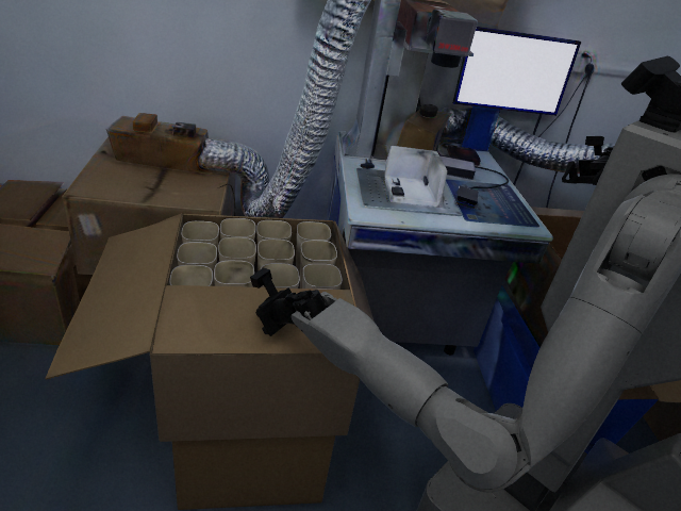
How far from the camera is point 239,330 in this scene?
3.886 ft

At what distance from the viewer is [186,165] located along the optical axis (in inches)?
73.94

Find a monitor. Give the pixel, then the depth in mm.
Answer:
(515,63), 1914 mm

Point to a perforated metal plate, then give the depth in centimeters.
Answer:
[369, 187], 167.5 centimeters

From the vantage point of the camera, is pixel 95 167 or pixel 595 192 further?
pixel 95 167

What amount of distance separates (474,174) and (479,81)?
378mm

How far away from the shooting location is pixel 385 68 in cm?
171.6

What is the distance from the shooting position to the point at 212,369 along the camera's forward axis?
1.15 metres

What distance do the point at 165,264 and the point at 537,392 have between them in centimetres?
97.9

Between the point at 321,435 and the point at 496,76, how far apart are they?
144.6cm

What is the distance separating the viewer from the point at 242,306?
1.25 m

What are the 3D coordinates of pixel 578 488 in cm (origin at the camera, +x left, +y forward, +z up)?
(-58.9, 126.3, -57.6)

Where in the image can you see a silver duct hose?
(322,93)

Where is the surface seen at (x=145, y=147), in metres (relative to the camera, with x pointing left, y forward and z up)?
(0.704, 1.836, 0.389)

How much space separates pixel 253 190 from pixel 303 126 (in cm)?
47.6

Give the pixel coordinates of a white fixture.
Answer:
(419, 177)

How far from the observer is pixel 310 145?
5.451 feet

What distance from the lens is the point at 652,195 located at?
81.3cm

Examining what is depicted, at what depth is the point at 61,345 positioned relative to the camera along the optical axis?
46.68 inches

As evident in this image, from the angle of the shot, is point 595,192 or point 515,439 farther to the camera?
point 595,192

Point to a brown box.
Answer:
(143, 133)

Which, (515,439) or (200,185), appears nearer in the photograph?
(515,439)

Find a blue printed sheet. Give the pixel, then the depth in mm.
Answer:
[503,205], 1707 mm
